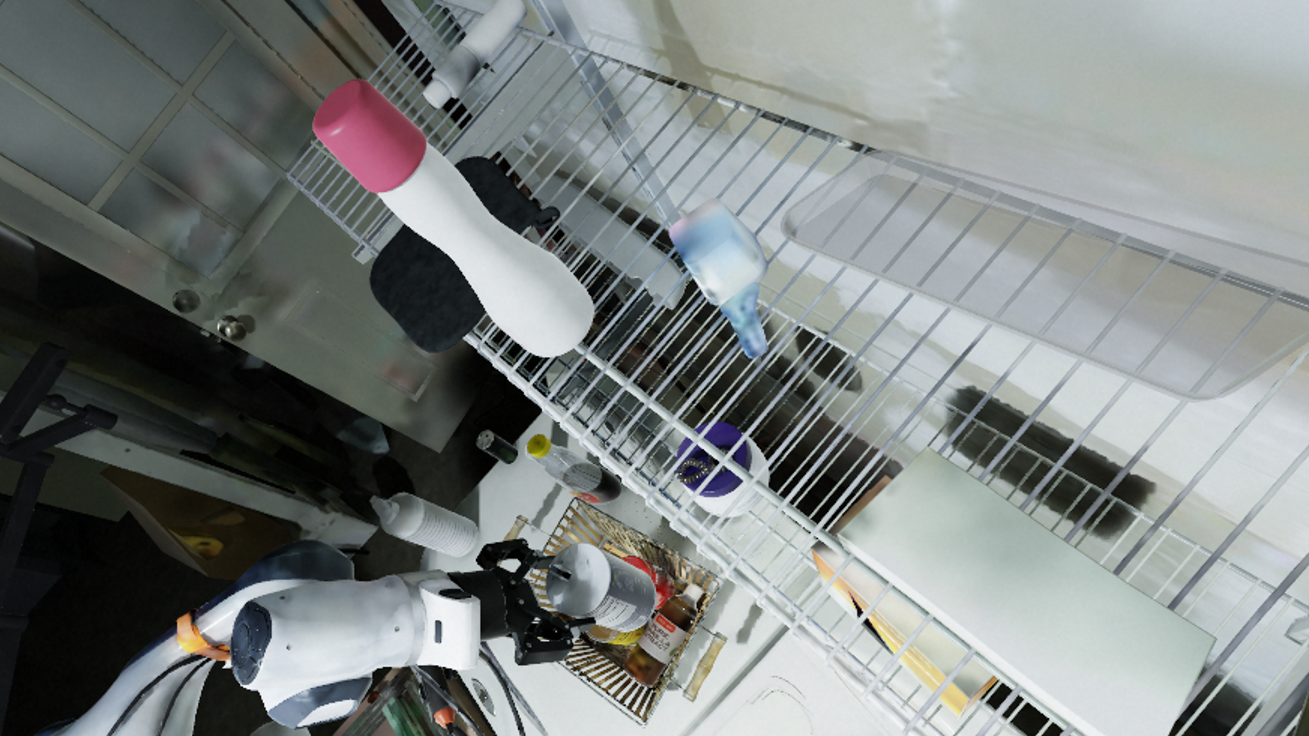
The pale box seen at 1135,700 is at a depth of two hundred seventy-two millimetres.
A gripper closing on the pale box seen at 1135,700 needs an opening of about sixty-six millimetres.
The vector from the translucent tray seen at 1161,299 to the pale box seen at 1135,700 has a length of two hundred twelve millimetres.
